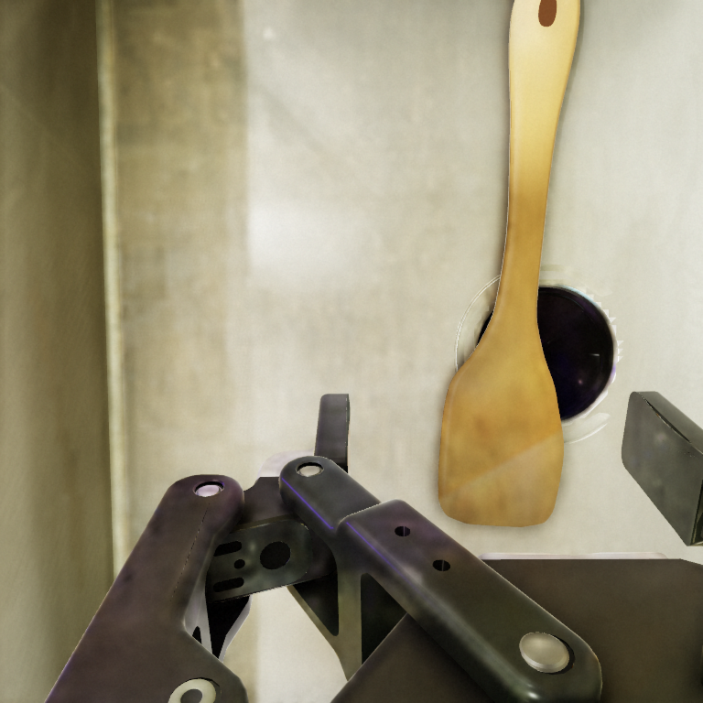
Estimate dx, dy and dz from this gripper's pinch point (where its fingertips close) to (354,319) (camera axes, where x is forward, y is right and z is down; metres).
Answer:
(0.207, -0.034, -0.037)

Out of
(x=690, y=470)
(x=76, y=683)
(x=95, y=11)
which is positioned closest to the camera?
(x=76, y=683)

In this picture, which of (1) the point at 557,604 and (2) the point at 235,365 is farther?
(2) the point at 235,365

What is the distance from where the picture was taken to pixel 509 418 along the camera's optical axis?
37.4 cm

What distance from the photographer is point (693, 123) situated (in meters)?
0.367

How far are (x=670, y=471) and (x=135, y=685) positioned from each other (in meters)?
0.119

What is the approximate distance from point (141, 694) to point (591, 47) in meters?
0.407

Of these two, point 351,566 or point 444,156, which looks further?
point 444,156

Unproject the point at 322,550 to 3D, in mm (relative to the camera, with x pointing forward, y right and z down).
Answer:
(116, -6, 38)

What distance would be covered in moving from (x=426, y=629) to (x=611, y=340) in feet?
1.134

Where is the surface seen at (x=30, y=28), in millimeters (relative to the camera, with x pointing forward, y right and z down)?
(284, -151, -151)

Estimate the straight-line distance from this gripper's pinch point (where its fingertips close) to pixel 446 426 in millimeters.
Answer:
210

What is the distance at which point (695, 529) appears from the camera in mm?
128

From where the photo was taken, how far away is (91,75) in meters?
0.351

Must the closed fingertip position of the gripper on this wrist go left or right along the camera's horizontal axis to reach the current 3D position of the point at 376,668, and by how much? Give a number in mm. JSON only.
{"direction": "left", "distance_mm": 33}

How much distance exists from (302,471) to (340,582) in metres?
0.024

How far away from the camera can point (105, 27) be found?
363 millimetres

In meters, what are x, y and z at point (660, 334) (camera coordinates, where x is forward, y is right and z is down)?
(0.376, 0.192, -0.011)

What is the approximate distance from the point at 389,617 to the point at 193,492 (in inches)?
1.58

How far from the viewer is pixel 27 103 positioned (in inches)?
11.06

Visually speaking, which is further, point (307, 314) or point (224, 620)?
point (307, 314)

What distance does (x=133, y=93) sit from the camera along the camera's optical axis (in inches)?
14.41

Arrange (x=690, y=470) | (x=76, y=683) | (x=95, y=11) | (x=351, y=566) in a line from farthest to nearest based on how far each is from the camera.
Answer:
(x=95, y=11)
(x=690, y=470)
(x=351, y=566)
(x=76, y=683)

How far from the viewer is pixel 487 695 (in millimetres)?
71

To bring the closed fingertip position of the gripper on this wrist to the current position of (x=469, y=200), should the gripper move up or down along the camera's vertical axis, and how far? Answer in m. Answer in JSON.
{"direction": "up", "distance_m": 0.110}

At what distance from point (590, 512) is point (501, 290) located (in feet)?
0.500

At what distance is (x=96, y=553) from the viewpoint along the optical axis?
35.1 centimetres
